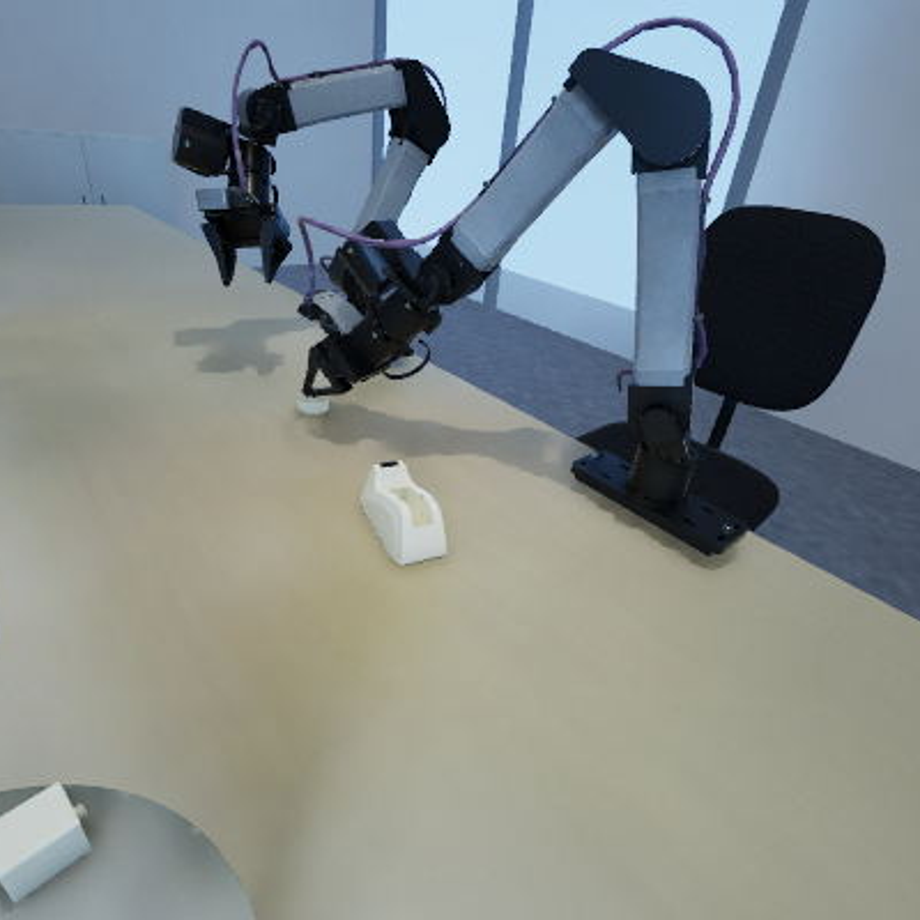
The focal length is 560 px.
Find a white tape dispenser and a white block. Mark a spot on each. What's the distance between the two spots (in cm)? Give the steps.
White tape dispenser: pixel (403, 525), depth ≈ 53.8 cm
White block: pixel (49, 836), depth ≈ 17.3 cm
Gap across the image ≈ 8.9 cm
Depth gap = 53.8 − 17.3 = 36.5 cm
Distance = √(gap across the image² + depth gap²) = √(8.9² + 36.5²) = 37.6 cm
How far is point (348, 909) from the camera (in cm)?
30.8
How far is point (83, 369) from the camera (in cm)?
87.4
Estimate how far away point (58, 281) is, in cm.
125.6
